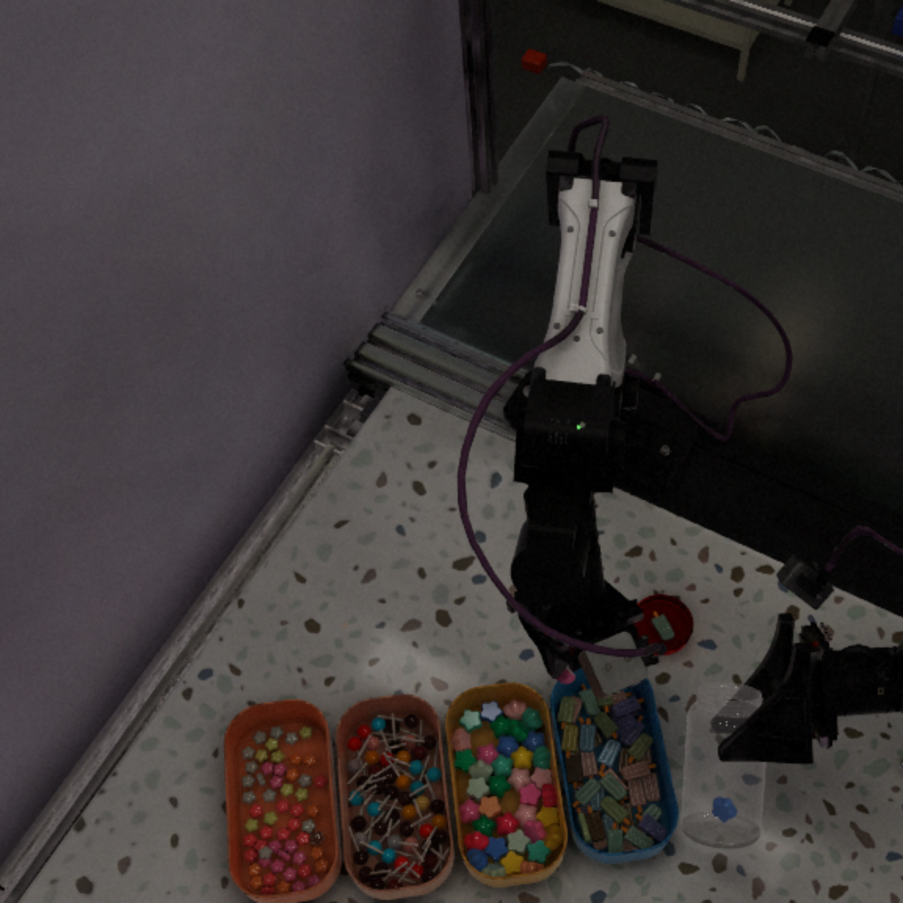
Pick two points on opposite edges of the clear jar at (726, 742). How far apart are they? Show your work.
Real span ≈ 14.2 cm
Endpoints: (719, 847), (730, 683)
Apparent span = √((730 − 719)² + (847 − 683)²) = 164 px
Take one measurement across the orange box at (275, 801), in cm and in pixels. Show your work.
Real span ≈ 10.4 cm
Endpoints: (225, 803), (336, 799)
Apparent span = √((336 − 225)² + (803 − 799)²) = 111 px
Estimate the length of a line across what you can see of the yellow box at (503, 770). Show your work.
Real span ≈ 19.4 cm
Endpoints: (491, 685), (519, 884)
Apparent span = √((519 − 491)² + (884 − 685)²) = 201 px
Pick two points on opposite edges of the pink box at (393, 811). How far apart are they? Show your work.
Real span ≈ 19.4 cm
Endpoints: (381, 696), (403, 898)
Apparent span = √((403 − 381)² + (898 − 696)²) = 203 px
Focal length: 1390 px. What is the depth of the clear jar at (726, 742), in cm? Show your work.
Distance from the camera = focal length × real span ÷ apparent span = 1390 × 14.2 ÷ 164 = 120.4 cm
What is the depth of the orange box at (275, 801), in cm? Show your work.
Distance from the camera = focal length × real span ÷ apparent span = 1390 × 10.4 ÷ 111 = 130.2 cm
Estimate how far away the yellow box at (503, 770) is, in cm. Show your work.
Distance from the camera = focal length × real span ÷ apparent span = 1390 × 19.4 ÷ 201 = 134.2 cm
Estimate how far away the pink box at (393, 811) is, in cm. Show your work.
Distance from the camera = focal length × real span ÷ apparent span = 1390 × 19.4 ÷ 203 = 132.8 cm
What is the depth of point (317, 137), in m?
1.348
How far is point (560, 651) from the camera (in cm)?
113.7
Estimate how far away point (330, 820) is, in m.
1.335
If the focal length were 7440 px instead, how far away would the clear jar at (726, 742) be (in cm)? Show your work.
Distance from the camera = focal length × real span ÷ apparent span = 7440 × 14.2 ÷ 164 = 644.2 cm
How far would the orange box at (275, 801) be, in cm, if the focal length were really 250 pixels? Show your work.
Distance from the camera = focal length × real span ÷ apparent span = 250 × 10.4 ÷ 111 = 23.4 cm
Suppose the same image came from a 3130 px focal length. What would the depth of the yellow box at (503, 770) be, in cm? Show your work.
Distance from the camera = focal length × real span ÷ apparent span = 3130 × 19.4 ÷ 201 = 302.1 cm
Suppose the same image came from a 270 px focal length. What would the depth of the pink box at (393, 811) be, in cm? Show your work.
Distance from the camera = focal length × real span ÷ apparent span = 270 × 19.4 ÷ 203 = 25.8 cm
